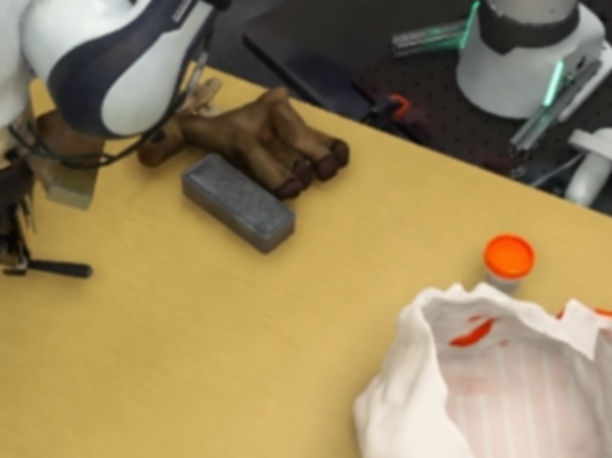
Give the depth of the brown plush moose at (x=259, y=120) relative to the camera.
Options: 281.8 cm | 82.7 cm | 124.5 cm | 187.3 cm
124.5 cm

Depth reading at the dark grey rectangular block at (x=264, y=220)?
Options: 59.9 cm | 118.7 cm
118.7 cm

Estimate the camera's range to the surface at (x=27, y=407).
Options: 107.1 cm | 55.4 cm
107.1 cm

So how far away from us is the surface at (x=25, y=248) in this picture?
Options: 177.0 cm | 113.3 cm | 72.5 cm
113.3 cm

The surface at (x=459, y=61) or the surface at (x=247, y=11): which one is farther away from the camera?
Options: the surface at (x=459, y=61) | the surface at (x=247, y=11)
the surface at (x=247, y=11)

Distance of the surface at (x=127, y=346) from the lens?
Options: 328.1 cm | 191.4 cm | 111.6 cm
111.6 cm

